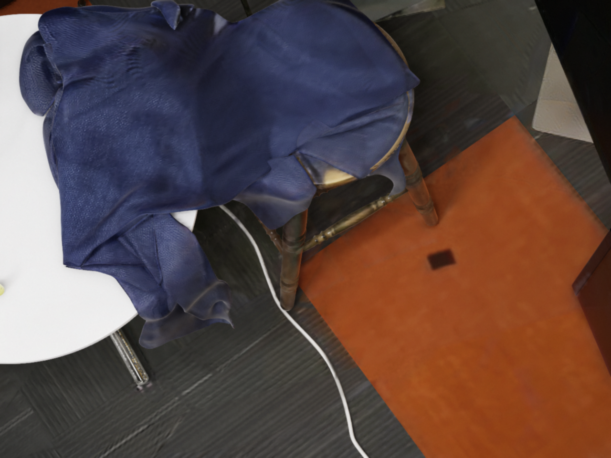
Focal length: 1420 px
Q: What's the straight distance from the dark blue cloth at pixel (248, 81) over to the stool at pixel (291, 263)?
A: About 46 cm.
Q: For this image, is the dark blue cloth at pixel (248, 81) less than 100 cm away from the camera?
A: No.
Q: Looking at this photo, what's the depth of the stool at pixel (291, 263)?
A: About 282 cm.
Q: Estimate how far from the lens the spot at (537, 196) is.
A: About 308 cm.
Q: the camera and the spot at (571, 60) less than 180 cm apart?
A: No.
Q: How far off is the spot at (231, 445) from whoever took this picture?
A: About 295 cm.
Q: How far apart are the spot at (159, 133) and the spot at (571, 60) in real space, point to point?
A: About 100 cm.
